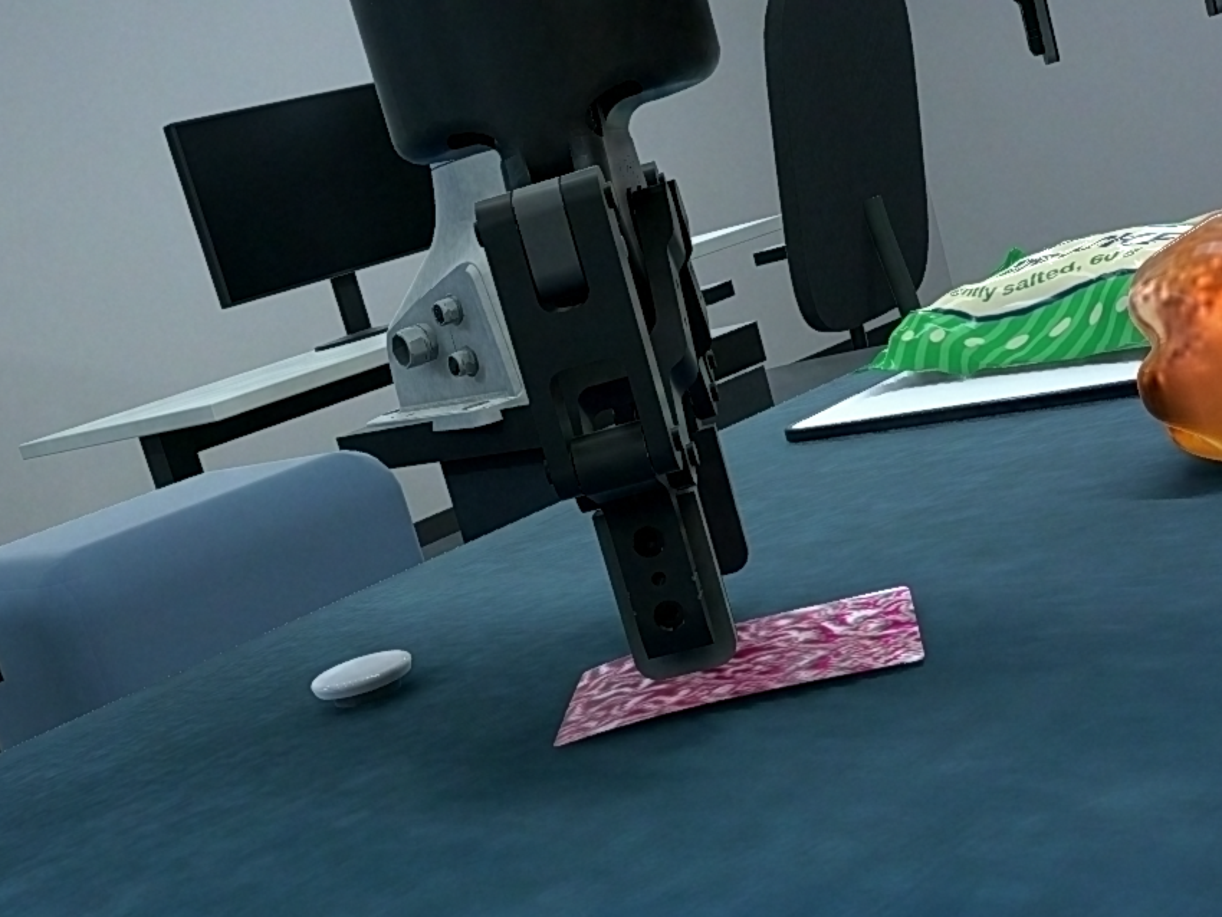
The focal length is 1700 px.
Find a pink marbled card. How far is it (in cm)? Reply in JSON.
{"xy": [765, 648], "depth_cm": 40.0}
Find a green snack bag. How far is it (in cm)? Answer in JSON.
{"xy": [1024, 315], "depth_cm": 65.5}
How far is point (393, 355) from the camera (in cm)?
103.3
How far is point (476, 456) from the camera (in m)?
0.95
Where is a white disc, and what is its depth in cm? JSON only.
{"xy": [390, 666], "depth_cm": 46.8}
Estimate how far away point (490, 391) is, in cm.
95.6
